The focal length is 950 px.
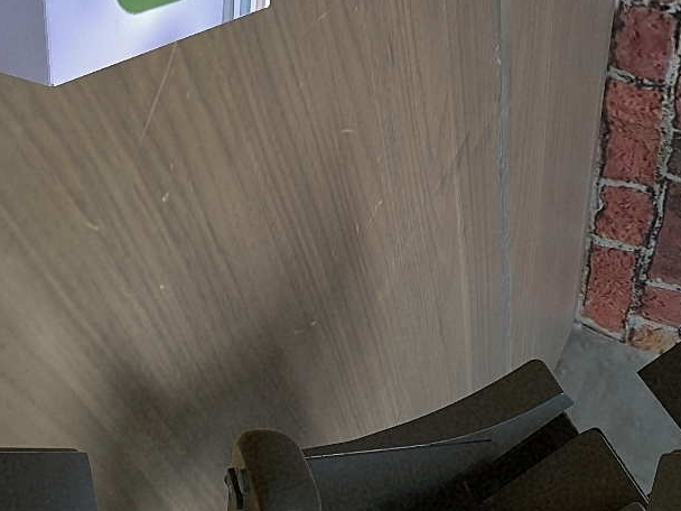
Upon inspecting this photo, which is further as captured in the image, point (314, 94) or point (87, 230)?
point (314, 94)

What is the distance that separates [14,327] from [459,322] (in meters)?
0.511

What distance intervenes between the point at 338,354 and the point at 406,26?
0.575ft

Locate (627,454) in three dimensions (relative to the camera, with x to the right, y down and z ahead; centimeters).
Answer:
(37.9, 26.2, 125.5)

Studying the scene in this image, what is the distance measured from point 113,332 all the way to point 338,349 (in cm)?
21.5

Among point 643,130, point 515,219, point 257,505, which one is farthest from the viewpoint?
point 643,130

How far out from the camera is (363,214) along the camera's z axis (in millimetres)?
481

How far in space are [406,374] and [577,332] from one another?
0.775 metres

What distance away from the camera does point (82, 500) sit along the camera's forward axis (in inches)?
4.54

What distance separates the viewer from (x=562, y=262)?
110.1 centimetres

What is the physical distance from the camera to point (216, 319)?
0.372 meters

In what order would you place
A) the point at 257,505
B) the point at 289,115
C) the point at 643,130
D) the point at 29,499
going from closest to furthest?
the point at 29,499, the point at 257,505, the point at 289,115, the point at 643,130

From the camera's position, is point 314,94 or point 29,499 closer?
point 29,499

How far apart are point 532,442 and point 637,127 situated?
733mm

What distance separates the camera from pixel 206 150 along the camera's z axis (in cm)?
32.7

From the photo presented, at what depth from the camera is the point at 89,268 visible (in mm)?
287

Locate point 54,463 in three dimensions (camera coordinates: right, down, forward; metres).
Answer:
(-0.031, 0.023, 0.103)

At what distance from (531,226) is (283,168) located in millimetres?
527

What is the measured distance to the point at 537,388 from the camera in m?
0.336

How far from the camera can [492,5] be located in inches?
22.21

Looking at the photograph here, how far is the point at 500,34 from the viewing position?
1.958 feet

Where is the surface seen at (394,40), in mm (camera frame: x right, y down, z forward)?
(25, -100, 448)

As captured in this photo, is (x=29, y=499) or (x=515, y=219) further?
(x=515, y=219)
